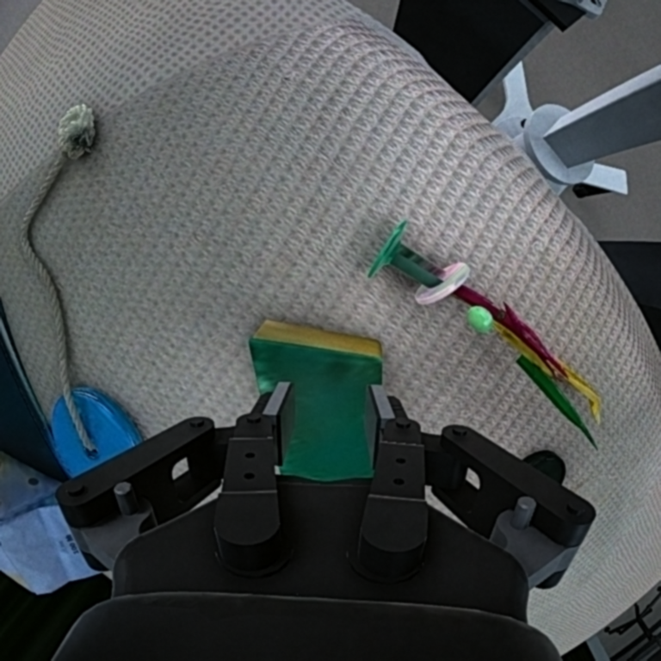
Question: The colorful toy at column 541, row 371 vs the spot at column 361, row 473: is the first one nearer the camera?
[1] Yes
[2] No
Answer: [1]

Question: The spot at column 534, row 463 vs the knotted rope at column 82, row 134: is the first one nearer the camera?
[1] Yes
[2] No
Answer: [2]

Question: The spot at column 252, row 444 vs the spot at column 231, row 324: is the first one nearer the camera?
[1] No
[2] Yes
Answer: [2]

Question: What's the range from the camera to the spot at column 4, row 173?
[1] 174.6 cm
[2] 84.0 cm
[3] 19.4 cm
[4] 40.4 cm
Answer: [3]

